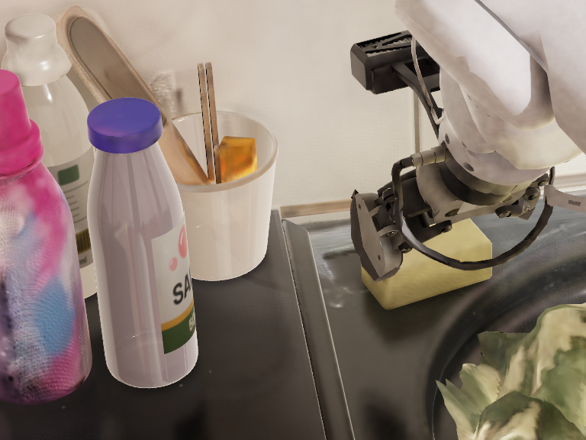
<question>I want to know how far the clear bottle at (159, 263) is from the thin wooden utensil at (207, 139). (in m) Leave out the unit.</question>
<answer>0.17</answer>
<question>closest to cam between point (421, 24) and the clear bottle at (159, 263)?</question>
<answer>point (421, 24)</answer>
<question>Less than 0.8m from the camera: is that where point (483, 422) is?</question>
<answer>Nope.</answer>
